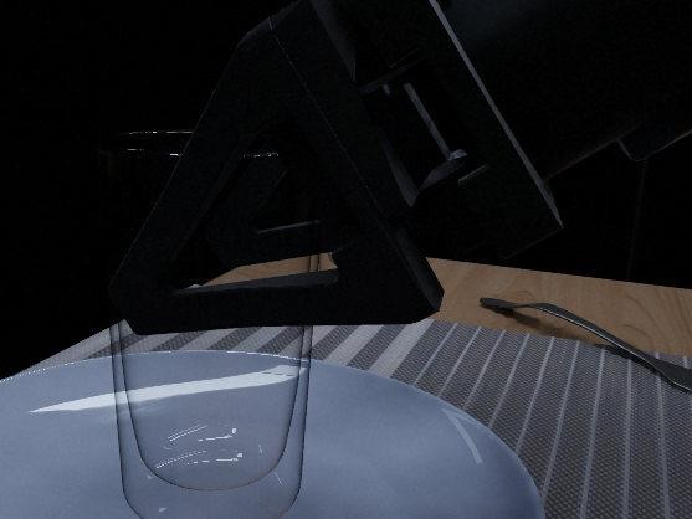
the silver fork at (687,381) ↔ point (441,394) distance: 11.5 centimetres
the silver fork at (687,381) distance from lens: 38.1 centimetres
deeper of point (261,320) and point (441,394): Point (441,394)
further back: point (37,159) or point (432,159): Point (37,159)
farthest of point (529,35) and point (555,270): Point (555,270)
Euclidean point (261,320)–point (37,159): 184.1 centimetres
